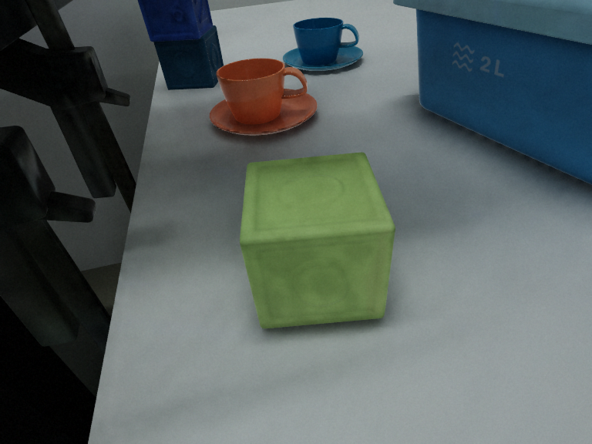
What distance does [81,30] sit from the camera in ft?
2.480

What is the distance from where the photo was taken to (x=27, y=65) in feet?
0.969

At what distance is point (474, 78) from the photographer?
0.832ft

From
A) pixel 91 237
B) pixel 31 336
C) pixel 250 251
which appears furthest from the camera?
pixel 91 237

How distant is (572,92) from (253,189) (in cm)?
18.6

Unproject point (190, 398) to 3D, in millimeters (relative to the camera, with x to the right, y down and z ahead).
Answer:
(-40, 68, 139)

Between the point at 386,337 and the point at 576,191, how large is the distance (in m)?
0.160

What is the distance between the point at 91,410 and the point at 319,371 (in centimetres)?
49.7

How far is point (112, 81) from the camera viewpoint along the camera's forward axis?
0.828 meters

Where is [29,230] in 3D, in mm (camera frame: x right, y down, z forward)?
(-146, 5, 199)

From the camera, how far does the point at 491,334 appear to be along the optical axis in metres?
0.150

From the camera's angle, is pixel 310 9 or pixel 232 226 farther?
pixel 310 9

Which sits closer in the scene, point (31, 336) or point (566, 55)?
point (566, 55)

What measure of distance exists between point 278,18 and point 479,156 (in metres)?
0.550

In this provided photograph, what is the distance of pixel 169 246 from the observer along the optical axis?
0.682 feet

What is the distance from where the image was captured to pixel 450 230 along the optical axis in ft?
0.657

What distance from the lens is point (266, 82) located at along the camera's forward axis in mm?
290
